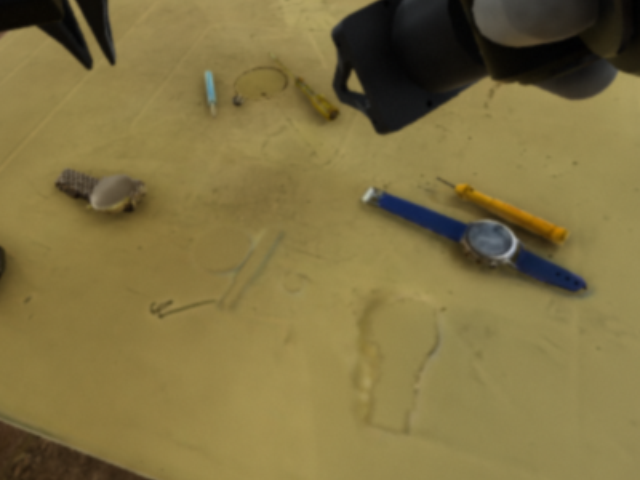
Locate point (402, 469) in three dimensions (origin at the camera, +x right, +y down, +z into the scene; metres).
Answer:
(0.042, 0.119, 0.240)

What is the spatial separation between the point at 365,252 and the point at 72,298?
0.672ft

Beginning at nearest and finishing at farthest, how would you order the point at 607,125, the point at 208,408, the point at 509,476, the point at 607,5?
the point at 607,5 < the point at 509,476 < the point at 208,408 < the point at 607,125

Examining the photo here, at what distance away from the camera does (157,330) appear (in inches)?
11.57

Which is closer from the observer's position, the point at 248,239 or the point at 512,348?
the point at 512,348

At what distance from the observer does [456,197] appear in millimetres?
348

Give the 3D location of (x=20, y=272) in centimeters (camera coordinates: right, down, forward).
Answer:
(-21.9, 2.4, 32.7)

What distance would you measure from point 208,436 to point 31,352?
13.4 centimetres

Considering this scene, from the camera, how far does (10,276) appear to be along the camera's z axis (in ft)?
1.069

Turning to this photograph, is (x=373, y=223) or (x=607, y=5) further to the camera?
(x=373, y=223)

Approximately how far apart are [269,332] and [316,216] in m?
0.097

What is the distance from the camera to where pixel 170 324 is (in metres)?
0.296

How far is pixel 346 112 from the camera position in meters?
0.412

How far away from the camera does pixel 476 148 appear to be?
37.7 cm

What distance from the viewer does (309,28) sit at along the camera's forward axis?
49.9 centimetres

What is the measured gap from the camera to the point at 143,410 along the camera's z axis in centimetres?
26.3

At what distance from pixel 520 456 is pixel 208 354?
181 mm
